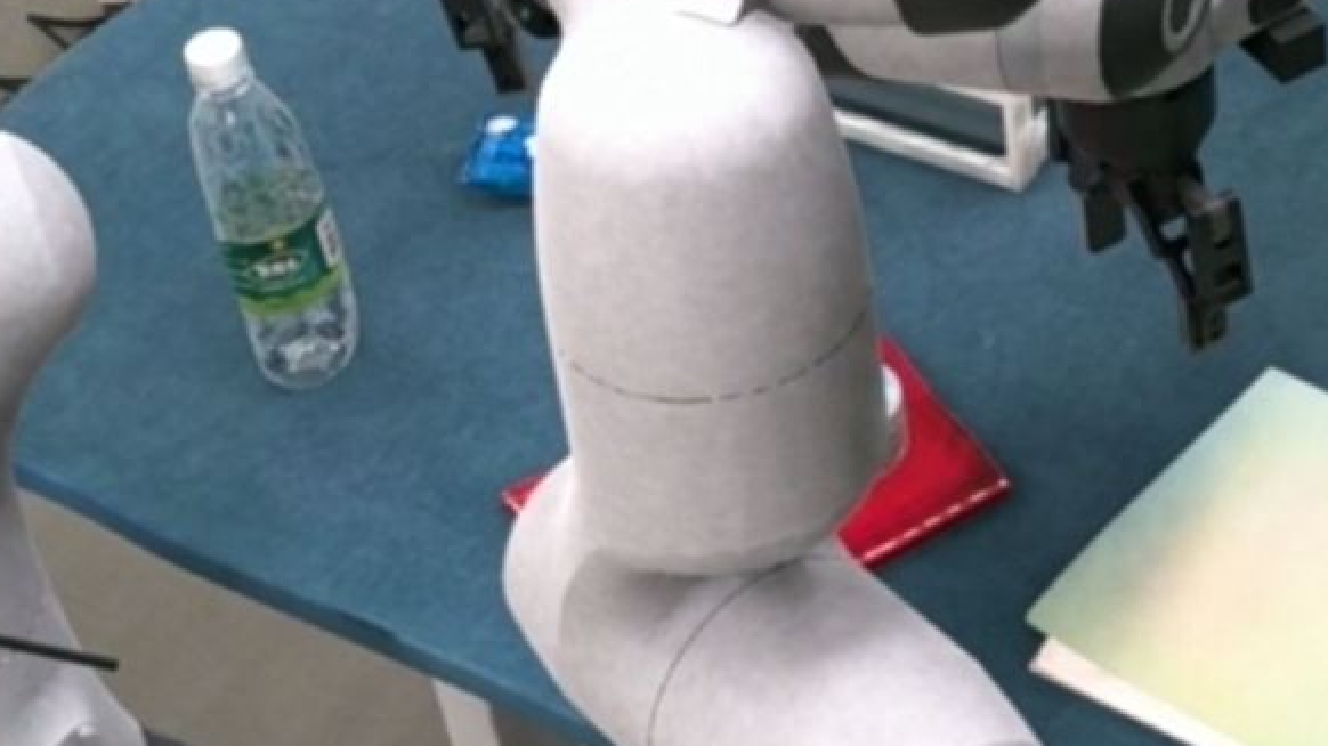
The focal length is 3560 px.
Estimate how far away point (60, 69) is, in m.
2.24
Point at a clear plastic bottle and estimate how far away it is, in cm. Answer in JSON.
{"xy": [302, 274], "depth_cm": 192.4}
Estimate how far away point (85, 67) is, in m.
2.23
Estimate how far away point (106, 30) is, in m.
2.26
